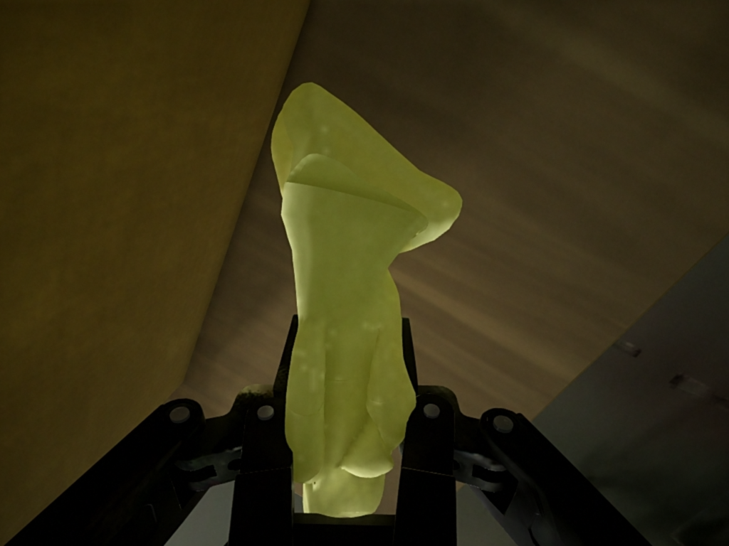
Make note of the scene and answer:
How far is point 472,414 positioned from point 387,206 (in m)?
0.258

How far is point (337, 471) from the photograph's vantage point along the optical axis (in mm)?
124

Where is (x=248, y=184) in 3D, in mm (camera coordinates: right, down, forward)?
(-78, -59, 301)

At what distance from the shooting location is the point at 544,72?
0.226m

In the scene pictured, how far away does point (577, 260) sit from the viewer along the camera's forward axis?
0.265m

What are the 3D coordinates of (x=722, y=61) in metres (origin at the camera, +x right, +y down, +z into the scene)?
(0.163, -0.096, 0.205)

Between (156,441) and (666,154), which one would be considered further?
(666,154)

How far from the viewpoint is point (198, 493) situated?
11.9cm

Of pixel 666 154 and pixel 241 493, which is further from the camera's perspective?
pixel 666 154

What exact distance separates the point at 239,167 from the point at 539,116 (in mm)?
172

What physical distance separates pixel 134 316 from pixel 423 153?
0.610 feet

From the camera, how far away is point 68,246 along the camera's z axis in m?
0.164

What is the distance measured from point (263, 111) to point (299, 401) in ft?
0.661

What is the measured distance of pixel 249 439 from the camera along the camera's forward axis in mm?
112

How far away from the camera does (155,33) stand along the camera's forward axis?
14.7 cm

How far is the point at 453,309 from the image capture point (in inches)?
11.96

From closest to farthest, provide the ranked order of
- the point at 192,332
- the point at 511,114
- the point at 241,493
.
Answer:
1. the point at 241,493
2. the point at 511,114
3. the point at 192,332
